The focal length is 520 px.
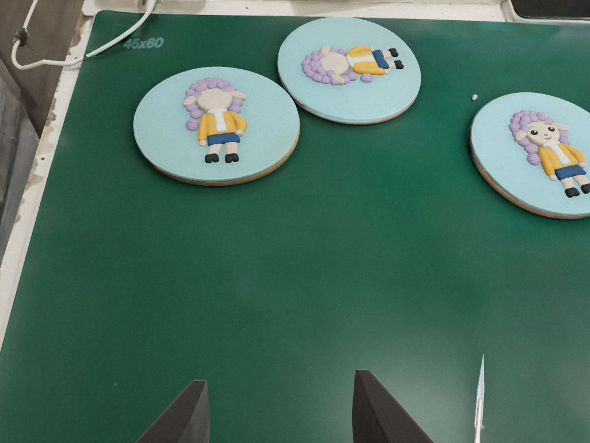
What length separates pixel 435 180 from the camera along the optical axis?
0.310 m

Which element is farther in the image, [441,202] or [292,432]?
[441,202]

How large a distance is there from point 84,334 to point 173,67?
0.190m

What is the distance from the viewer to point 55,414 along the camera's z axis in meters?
0.223

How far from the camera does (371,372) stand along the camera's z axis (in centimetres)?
10.4

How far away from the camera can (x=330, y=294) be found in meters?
0.264

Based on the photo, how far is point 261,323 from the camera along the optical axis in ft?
0.830

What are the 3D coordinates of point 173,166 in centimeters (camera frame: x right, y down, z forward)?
(-6.9, -3.1, 29.4)

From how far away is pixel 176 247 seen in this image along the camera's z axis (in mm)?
273

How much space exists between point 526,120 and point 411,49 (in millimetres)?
100

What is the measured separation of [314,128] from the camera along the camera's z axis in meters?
0.327

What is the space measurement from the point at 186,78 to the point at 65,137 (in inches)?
3.30

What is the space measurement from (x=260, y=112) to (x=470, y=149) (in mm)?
132

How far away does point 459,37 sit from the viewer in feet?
1.265

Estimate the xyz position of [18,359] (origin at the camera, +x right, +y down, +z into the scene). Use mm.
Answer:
(-123, 61, 232)

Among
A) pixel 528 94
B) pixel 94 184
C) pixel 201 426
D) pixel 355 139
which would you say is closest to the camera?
pixel 201 426

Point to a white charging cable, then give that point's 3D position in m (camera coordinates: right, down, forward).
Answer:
[22, 38], at (-0.214, -0.143, 0.409)

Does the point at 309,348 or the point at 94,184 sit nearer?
the point at 309,348
